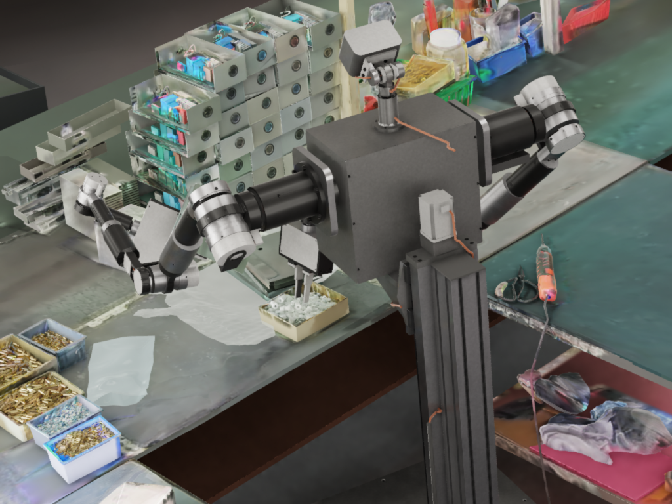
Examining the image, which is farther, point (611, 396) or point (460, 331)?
point (611, 396)

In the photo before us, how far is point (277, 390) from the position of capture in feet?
15.87

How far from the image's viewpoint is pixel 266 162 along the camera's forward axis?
15.533 feet

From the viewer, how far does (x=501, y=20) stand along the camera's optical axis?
534.8 cm

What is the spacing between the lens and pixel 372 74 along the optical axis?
3638 millimetres

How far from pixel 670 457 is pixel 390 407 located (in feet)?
3.65

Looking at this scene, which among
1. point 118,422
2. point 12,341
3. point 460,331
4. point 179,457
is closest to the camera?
point 460,331

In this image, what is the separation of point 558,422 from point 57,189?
4.834 ft

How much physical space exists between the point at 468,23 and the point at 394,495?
178.2 cm

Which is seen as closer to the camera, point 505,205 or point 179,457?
point 505,205

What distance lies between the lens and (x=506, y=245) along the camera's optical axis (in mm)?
4532

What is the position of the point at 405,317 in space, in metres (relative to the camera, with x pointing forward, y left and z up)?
(3.733, -0.141, -0.135)

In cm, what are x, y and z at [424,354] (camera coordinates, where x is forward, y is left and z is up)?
(372.9, -18.0, -20.8)

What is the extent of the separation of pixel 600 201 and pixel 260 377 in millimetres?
1109

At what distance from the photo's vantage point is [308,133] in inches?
146.74

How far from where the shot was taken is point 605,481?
14.168 feet

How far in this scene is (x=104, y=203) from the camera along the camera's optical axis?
4149mm

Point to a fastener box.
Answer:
(333, 315)
